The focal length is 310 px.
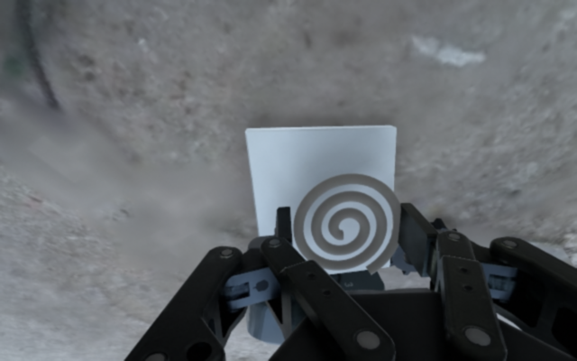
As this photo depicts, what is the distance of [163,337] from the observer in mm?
77

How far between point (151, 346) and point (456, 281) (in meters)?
0.08

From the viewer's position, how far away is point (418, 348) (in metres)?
0.07

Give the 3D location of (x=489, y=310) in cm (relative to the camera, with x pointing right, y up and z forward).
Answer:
(5.1, -3.3, 7.7)

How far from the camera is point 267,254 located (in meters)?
0.11

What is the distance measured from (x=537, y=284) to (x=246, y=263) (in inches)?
4.17

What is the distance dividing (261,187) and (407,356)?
108 millimetres

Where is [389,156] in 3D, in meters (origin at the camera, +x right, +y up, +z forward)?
(0.053, 0.013, 0.162)

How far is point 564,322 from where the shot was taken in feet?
0.33

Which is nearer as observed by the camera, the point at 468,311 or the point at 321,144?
the point at 468,311

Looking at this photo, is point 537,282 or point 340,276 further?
point 340,276

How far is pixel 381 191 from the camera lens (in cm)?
15.5

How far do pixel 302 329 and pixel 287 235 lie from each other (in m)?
0.05

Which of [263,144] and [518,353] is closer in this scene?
[518,353]

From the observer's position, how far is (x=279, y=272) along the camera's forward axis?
0.338 ft

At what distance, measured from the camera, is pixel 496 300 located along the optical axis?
11.8 centimetres

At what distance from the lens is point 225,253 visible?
11.5cm

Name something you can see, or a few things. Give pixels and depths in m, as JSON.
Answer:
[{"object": "grey mosquito coil", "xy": [318, 236], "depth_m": 0.159}]
